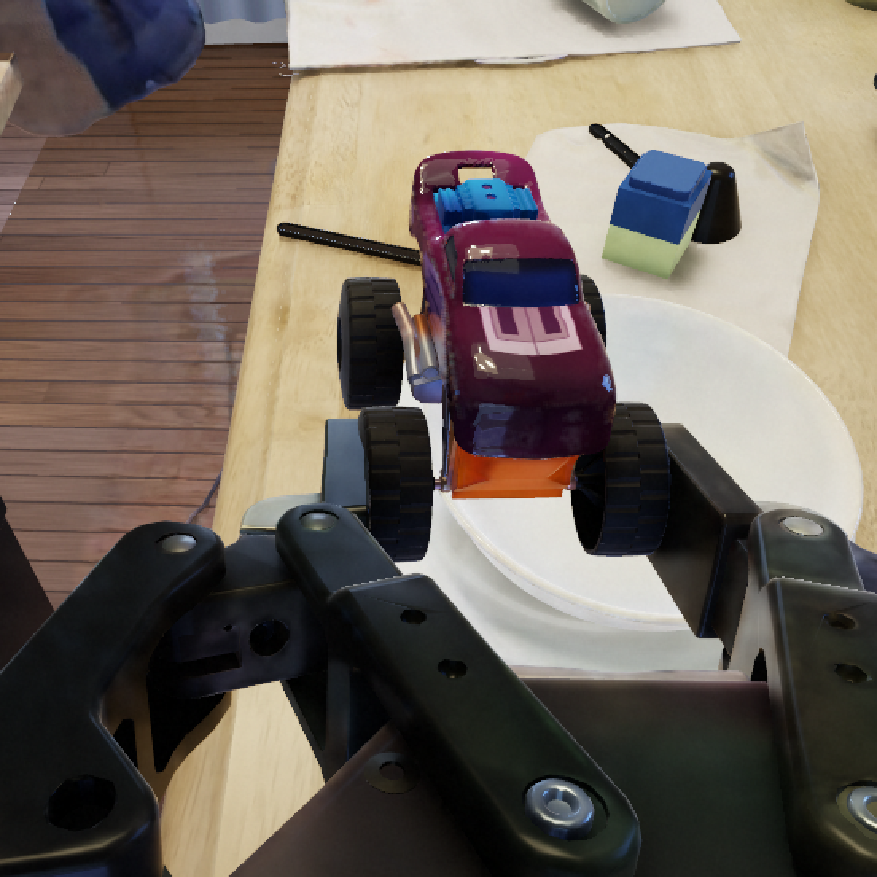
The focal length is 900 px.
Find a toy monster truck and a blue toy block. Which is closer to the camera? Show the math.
Toy monster truck: pixel (530, 395), depth ~ 13.5 cm
Blue toy block: pixel (674, 183), depth ~ 38.6 cm
Comparison: 13.5 < 38.6
Answer: toy monster truck
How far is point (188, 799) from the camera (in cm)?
27.2
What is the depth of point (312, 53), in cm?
56.6
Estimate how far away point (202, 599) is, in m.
0.111
